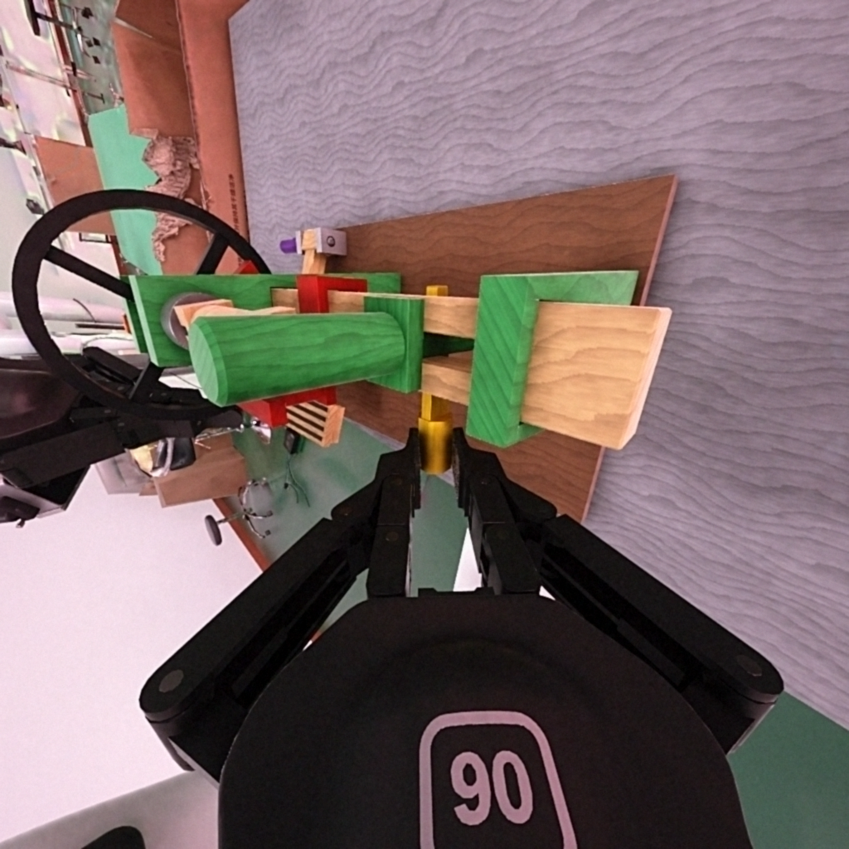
the flywheel at (56,218) camera distance	13.7 centimetres
sideways offset of the flywheel at (56,218) from fingertips	left: 15.9 centimetres
